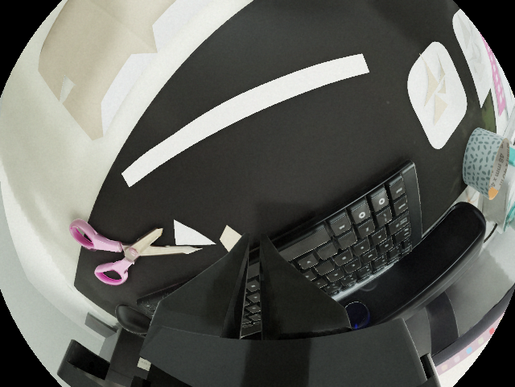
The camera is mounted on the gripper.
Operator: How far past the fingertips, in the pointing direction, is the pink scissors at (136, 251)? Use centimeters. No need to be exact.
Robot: About 2 centimeters, forward only.
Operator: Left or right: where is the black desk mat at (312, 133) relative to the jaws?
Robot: That's right.
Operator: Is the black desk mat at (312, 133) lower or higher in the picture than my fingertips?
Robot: The black desk mat at (312, 133) is higher in the picture.
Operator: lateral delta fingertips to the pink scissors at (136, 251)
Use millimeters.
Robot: 120 millimeters left, roughly.
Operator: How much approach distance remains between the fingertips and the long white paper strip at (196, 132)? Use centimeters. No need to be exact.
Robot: Roughly 3 centimeters.
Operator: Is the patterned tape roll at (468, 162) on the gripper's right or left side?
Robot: Easy: right.
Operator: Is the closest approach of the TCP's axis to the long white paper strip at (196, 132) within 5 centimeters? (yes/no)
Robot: no
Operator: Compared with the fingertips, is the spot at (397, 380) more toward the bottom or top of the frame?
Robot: The spot at (397, 380) is closer to the bottom edge than the fingertips.
